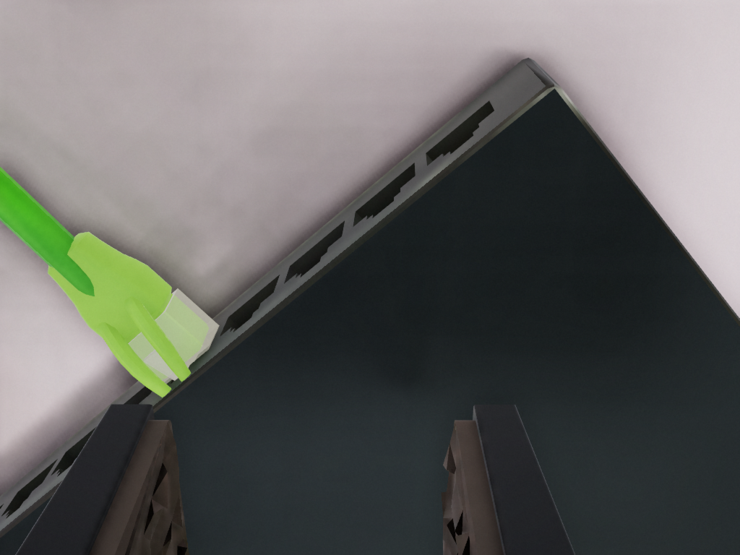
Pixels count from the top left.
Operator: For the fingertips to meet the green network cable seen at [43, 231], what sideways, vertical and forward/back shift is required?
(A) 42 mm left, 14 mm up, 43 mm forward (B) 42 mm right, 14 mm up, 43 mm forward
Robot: (A)
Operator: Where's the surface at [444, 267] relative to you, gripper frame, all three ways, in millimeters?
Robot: 16 mm right, 12 mm up, 35 mm forward
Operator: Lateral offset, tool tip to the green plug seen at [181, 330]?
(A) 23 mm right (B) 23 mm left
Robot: (B)
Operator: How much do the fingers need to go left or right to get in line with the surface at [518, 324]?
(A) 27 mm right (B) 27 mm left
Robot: (A)
